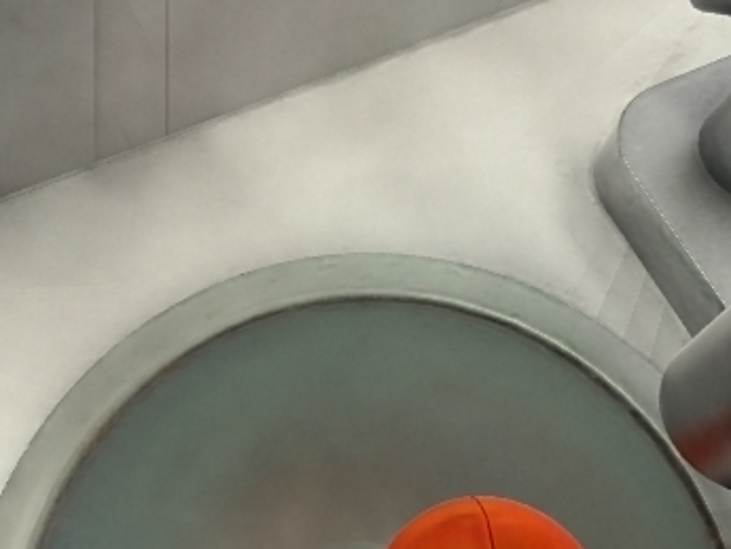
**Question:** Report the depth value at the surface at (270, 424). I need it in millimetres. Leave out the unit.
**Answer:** 231

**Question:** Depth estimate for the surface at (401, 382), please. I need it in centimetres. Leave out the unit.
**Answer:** 23.1

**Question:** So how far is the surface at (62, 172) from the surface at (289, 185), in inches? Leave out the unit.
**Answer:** 2.2

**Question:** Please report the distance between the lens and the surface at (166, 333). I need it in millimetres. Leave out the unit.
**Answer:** 198

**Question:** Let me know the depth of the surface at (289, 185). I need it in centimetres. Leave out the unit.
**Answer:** 22.2

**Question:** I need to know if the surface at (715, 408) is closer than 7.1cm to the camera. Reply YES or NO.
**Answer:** NO

